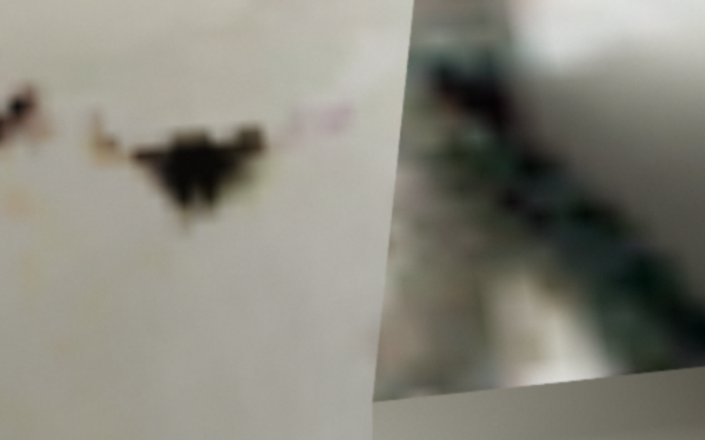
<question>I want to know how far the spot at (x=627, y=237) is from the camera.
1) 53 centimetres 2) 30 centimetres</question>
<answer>1</answer>
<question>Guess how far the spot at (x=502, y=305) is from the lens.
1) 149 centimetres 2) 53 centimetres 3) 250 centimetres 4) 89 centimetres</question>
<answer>2</answer>
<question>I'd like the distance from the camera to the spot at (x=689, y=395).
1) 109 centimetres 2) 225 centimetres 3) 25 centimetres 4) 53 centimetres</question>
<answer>4</answer>
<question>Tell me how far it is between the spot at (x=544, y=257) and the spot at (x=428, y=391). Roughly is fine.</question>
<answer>2 centimetres</answer>
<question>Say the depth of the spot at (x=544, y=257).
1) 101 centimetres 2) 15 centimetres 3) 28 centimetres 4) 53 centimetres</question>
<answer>4</answer>
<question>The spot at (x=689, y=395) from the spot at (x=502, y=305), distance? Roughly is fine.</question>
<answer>2 centimetres</answer>
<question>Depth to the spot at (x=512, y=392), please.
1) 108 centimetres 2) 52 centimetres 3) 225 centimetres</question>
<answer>2</answer>
